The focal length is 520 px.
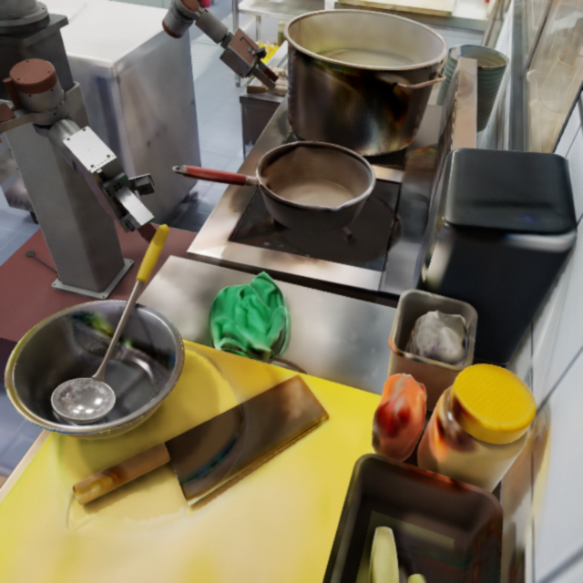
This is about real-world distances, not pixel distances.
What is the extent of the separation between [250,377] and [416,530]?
0.322 metres

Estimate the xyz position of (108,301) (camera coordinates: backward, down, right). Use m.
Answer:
(-0.716, 0.013, -0.254)

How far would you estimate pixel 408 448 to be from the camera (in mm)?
476

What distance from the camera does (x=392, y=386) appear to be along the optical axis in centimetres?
47.0

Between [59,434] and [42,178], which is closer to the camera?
[59,434]

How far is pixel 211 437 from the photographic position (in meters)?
0.645

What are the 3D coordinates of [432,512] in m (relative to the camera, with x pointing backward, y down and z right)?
(-0.471, 0.202, 0.129)

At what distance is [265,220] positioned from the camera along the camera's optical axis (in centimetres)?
100.8

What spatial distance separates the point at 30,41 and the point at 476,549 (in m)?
1.126

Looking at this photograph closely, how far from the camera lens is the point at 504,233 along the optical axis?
1.593 ft

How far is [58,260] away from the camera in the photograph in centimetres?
143.4

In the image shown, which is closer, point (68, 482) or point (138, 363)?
point (68, 482)

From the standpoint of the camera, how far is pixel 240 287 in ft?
2.761

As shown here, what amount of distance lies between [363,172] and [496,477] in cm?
67.8

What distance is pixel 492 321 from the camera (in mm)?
558

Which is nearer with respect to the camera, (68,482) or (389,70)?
(68,482)

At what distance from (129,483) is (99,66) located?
4.491 ft
